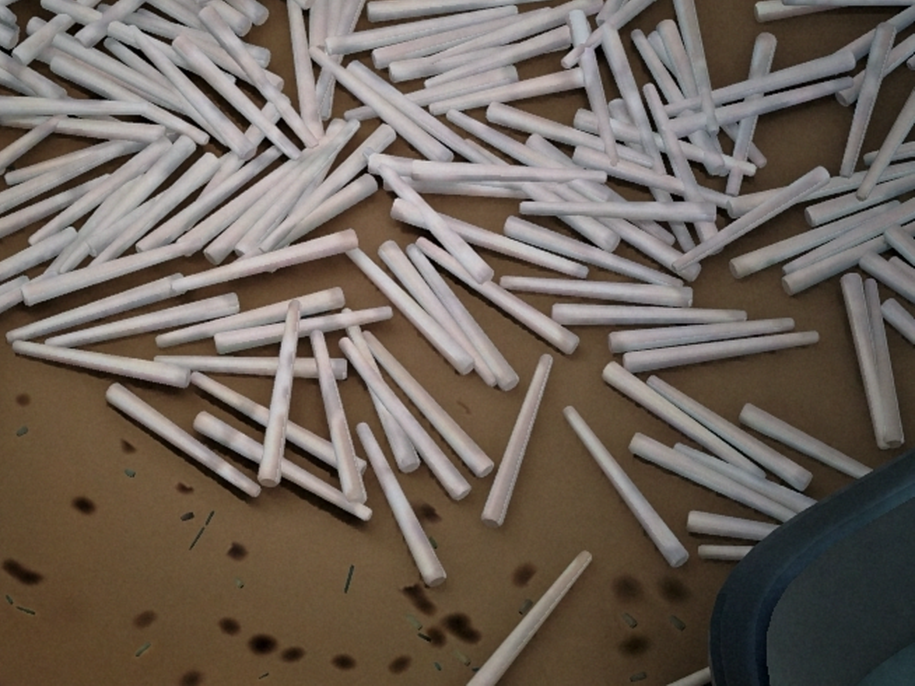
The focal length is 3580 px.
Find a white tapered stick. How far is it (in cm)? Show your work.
Location: (652, 210)
Opposite edges: (520, 212), (715, 212)
Apparent size = 715 - 520 = 195 px
True size: about 5.3 cm
Depth = focal length * true size / apparent size = 3580 * 5.3 / 195 = 97.3 cm
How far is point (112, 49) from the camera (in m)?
1.002
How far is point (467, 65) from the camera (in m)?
0.999
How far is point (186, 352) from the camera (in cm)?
95.8
